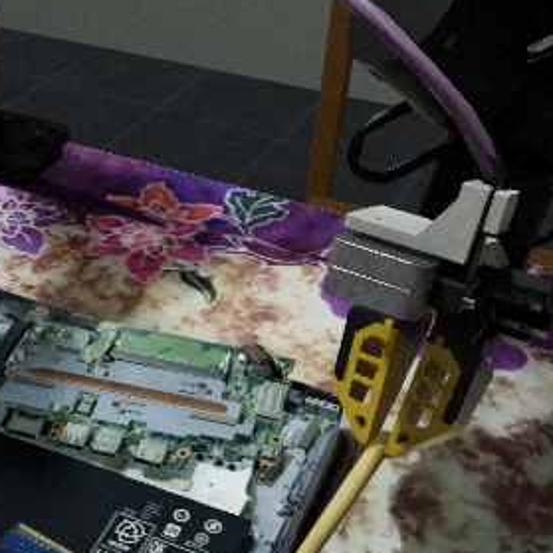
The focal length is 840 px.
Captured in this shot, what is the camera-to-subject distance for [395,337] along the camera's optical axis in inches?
15.59

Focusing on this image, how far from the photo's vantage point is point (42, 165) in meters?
0.727

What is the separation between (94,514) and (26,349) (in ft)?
0.411

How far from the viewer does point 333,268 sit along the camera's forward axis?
13.56 inches

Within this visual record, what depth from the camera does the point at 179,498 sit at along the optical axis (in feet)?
1.344

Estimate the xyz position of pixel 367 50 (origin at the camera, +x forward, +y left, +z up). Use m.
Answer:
(0.374, -0.037, 0.092)

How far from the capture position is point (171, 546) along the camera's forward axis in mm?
385

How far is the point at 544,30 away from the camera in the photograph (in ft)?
1.271

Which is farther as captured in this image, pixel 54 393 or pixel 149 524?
pixel 54 393

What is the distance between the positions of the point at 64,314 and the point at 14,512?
170mm

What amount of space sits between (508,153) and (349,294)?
0.121 metres

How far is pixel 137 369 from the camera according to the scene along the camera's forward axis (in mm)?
477

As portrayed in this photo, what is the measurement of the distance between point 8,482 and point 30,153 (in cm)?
36.1

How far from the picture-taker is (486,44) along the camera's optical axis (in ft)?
1.201

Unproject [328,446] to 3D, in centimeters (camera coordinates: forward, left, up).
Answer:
(45.9, -2.8, -9.4)

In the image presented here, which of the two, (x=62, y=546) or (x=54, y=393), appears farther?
(x=54, y=393)
